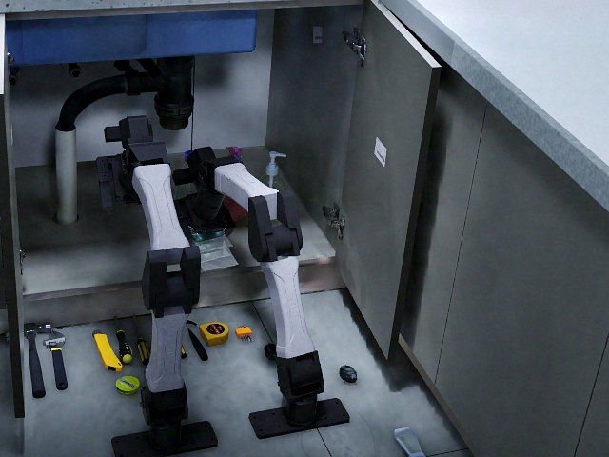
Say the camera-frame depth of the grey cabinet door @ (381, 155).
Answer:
2.22 metres from the camera.
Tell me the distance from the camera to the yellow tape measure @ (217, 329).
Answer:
About 2.44 metres from the camera.
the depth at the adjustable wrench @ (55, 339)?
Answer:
Estimated at 2.38 metres.
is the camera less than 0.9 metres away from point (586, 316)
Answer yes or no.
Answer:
no
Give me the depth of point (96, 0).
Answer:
It's 2.01 metres away.
